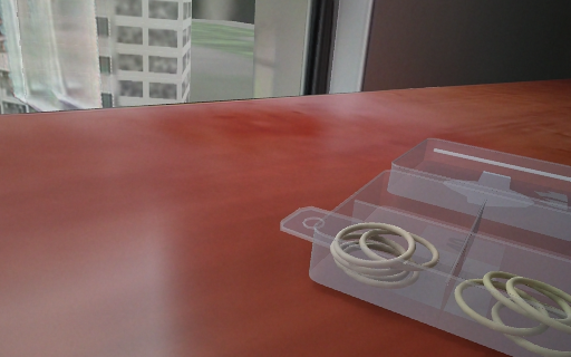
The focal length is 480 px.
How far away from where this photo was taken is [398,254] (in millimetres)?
127

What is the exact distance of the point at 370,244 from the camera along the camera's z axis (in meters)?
0.130

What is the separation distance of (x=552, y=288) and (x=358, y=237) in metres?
0.048

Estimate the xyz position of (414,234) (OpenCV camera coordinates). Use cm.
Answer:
(3.5, 1.5, 13.0)

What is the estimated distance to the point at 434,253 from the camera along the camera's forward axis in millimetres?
122

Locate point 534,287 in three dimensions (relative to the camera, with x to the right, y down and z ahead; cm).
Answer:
(6.1, 2.7, 11.7)

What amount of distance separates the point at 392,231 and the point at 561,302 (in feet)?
0.138

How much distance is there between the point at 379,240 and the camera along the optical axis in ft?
0.429

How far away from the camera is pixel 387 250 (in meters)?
0.129

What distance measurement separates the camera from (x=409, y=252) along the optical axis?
115mm

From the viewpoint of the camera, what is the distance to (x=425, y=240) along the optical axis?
0.419ft

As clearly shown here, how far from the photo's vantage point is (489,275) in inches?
4.51
